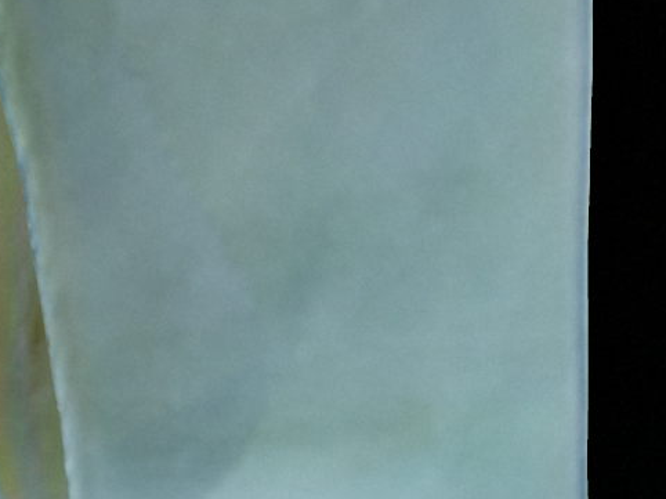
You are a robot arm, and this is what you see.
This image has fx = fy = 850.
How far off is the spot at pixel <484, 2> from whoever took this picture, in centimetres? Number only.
8.5
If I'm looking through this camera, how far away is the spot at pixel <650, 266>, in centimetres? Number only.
11.9
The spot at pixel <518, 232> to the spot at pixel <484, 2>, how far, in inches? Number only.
1.0
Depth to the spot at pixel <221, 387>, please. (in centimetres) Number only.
9.6
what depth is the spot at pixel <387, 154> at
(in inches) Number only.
3.5
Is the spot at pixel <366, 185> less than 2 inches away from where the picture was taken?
no
